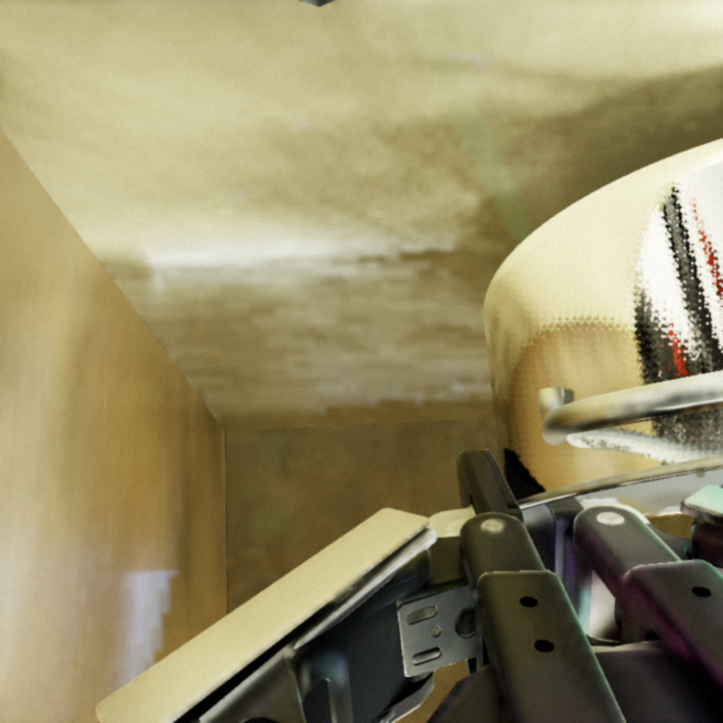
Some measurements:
Estimate the distance from the camera to pixel x=515, y=389. Answer in cm. Return JSON. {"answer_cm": 14.9}
Let me know the depth of pixel x=297, y=0. Answer in cm. Return JSON. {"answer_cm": 11.0}
Which is nearer in depth, pixel x=326, y=264 or pixel x=692, y=236? Return JSON. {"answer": "pixel x=692, y=236"}
Estimate depth: pixel x=240, y=356. Answer in cm. Return JSON. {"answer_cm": 29.6}
how far is it pixel x=692, y=236 to pixel x=648, y=461
Answer in cm. Return JSON. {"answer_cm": 3.9}
Please give distance of pixel x=414, y=22 from pixel x=326, y=264. Answer in cm. Return JSON. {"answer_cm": 9.9}
Length of the straight line joining pixel x=240, y=356 and pixel x=297, y=0? Answer in cm. Return JSON. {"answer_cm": 19.8}
Is the gap between the camera and pixel x=648, y=461 smaller than 8 centimeters? Return JSON. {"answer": false}
